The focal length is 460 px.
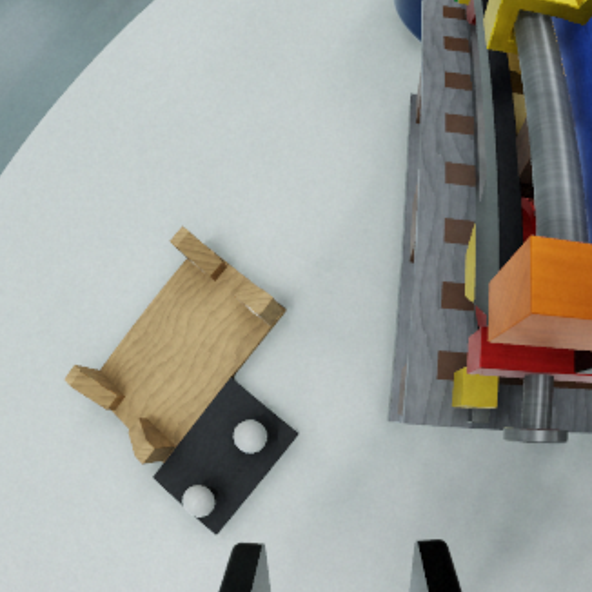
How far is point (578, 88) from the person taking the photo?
7.0 centimetres

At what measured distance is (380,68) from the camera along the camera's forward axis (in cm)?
31.6

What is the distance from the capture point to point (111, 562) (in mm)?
249

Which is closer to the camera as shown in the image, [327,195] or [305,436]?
[305,436]

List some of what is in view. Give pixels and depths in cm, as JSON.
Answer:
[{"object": "cradle", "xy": [166, 374], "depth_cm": 27.0}]

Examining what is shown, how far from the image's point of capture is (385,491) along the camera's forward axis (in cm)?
23.9

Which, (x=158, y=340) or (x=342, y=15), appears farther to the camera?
(x=342, y=15)

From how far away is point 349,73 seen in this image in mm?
318

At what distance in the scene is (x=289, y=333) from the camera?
27.2 cm

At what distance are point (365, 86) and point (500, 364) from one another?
0.282 meters

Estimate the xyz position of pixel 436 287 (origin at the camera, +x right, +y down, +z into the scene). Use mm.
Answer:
(49, -3, 156)

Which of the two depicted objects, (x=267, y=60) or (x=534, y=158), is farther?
(x=267, y=60)

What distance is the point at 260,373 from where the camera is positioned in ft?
0.879

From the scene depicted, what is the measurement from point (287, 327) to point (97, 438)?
14.6 centimetres

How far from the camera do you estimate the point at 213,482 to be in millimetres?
249

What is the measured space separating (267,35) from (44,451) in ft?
1.186

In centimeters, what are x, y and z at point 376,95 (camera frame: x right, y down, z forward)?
(5.6, -14.7, 30.9)

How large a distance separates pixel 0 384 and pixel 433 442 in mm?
307
